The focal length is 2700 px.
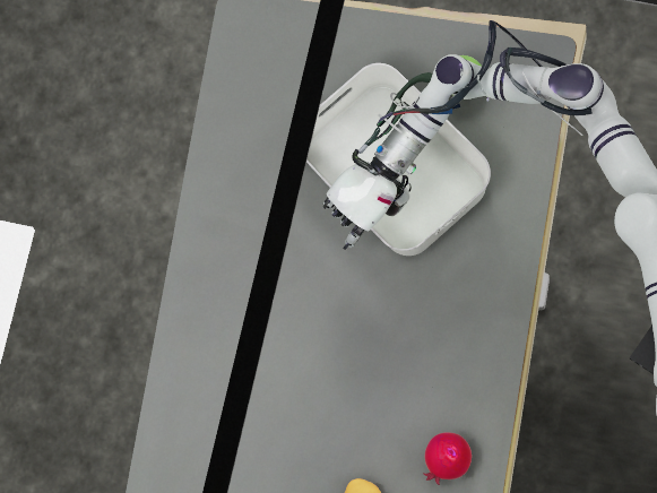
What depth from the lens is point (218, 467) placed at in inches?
95.39

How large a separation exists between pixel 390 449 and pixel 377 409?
6.9 cm

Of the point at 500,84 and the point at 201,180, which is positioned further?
the point at 201,180

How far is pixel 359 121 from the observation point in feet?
14.843

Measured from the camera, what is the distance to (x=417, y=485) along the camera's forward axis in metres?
4.378

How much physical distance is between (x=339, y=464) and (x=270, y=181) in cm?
49.2

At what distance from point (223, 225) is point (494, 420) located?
0.559 metres

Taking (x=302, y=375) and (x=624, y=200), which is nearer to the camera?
(x=624, y=200)

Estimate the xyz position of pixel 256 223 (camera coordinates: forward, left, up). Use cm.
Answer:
(450.4, 12.1, 3.9)

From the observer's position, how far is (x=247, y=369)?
2441 millimetres

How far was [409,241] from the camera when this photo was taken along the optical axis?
4469 mm

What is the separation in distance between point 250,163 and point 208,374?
36.5cm

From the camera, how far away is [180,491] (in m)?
4.413

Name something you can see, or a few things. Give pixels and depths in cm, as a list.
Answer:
- pink round fruit [451,452]: 431.1 cm

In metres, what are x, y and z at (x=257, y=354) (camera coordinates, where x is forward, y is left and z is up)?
(2.443, 0.064, -0.098)

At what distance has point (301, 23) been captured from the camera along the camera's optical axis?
4.576m

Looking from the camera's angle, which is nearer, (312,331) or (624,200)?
(624,200)

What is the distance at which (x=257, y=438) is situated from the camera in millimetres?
4421
